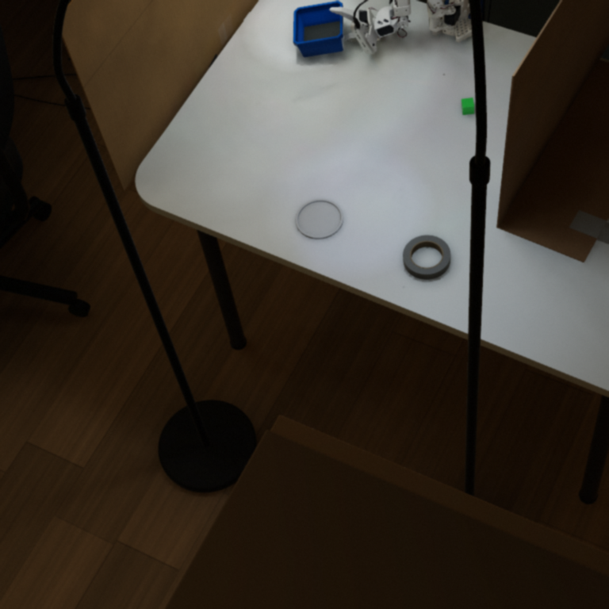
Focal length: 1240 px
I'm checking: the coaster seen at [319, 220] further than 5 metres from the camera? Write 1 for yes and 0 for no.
0

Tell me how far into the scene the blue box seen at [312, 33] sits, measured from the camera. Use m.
2.83 metres

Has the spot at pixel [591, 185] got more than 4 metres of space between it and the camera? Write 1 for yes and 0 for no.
0

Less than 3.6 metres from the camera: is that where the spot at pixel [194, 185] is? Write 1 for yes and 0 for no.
1

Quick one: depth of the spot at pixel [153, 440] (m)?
3.16 metres

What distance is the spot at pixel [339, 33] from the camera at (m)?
2.73 metres

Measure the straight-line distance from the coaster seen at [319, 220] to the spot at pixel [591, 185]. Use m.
0.56 metres

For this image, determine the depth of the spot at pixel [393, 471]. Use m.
1.11 metres

